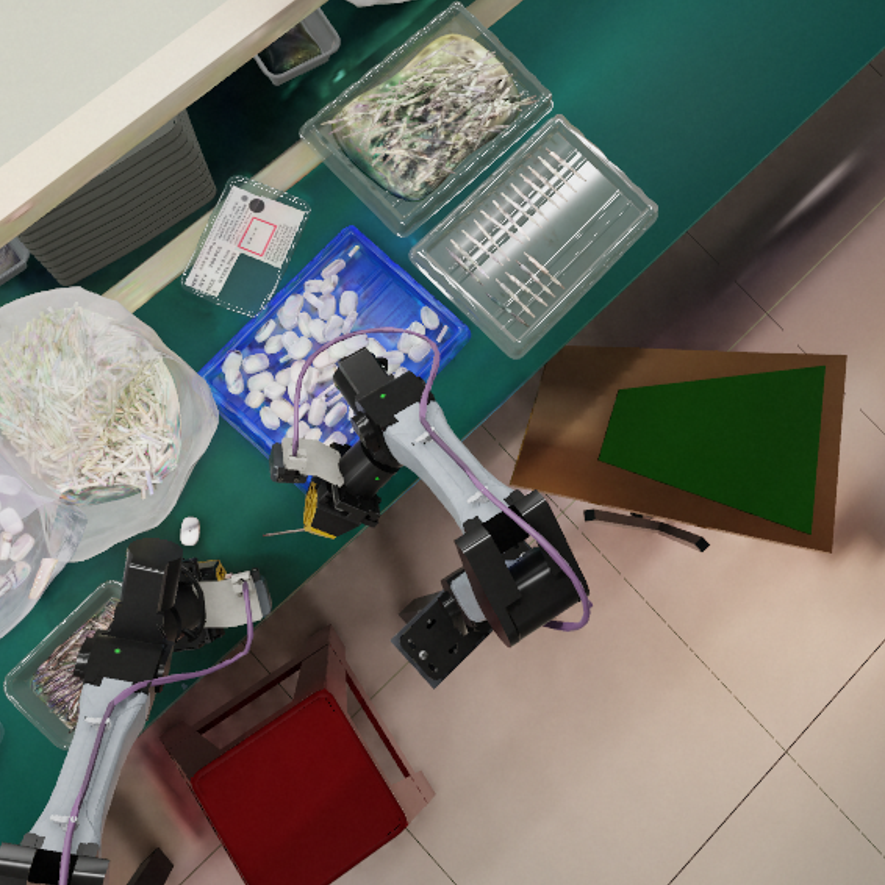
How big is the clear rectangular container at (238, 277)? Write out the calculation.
Actual size ≈ 18.0 cm
Edges: (218, 306), (274, 187)
Size in the image = √((274 − 218)² + (306 − 187)²) = 132 px
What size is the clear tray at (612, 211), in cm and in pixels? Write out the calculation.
Actual size ≈ 29.8 cm
Edges: (459, 309), (608, 161)
Size in the image = √((608 − 459)² + (309 − 161)²) = 210 px
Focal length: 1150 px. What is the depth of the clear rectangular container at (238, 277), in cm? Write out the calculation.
Distance = focal length × actual size ÷ size in the image = 1150 × 18.0 ÷ 132 = 156.8 cm
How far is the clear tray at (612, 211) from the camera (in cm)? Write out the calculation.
Distance = focal length × actual size ÷ size in the image = 1150 × 29.8 ÷ 210 = 163.2 cm
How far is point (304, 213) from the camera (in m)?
1.550
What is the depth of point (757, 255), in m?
2.445
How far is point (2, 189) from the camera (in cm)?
103.6
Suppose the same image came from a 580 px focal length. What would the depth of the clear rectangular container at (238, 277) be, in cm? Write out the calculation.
Distance = focal length × actual size ÷ size in the image = 580 × 18.0 ÷ 132 = 79.1 cm
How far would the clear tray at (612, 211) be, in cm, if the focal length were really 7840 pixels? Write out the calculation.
Distance = focal length × actual size ÷ size in the image = 7840 × 29.8 ÷ 210 = 1112.5 cm
